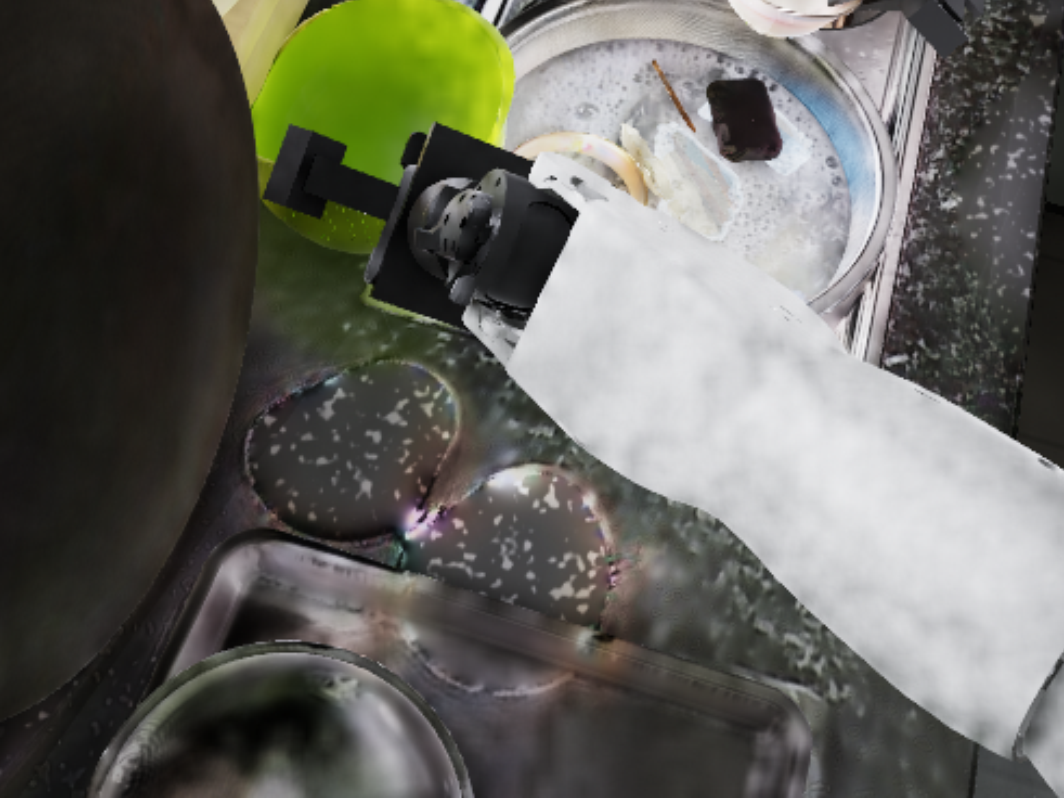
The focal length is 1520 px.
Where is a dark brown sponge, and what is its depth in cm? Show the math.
Location: (759, 131)
Opposite edges: (710, 125), (775, 114)
Size in the image = sqrt((775 - 710)^2 + (125 - 114)^2) = 66 px
Physical size: about 5.4 cm
Depth = focal length * physical size / size in the image = 1520 * 5.4 / 66 = 124.4 cm
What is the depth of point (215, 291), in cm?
94.3
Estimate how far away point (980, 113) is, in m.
1.241
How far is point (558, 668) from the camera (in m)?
0.945
